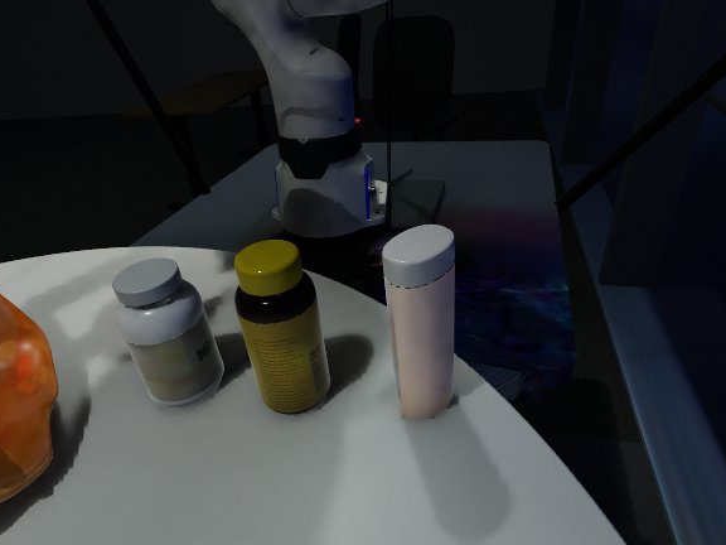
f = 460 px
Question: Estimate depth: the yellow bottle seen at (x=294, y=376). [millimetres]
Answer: 283 mm

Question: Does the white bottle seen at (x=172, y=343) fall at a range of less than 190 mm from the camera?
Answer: no

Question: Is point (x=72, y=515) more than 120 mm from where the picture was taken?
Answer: yes

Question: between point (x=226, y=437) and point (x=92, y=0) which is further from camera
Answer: point (x=92, y=0)

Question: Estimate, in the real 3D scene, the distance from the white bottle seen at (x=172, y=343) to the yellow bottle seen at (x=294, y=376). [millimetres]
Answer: 82 mm

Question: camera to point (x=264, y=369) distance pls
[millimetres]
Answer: 282 mm

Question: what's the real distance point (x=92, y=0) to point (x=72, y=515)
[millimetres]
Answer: 835 mm

